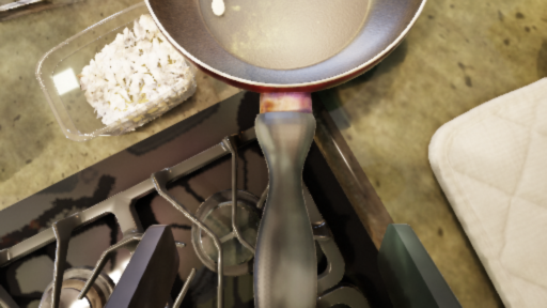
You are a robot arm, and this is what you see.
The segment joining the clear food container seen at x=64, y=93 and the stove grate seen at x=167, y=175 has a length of 18.0 cm.
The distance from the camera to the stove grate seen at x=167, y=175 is 32.5 cm.
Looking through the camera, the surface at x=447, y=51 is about 19.9 cm away.
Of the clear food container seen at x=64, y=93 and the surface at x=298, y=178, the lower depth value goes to the surface at x=298, y=178.
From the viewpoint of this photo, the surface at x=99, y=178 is 36.1 cm away.
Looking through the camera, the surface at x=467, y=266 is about 17.6 cm away.
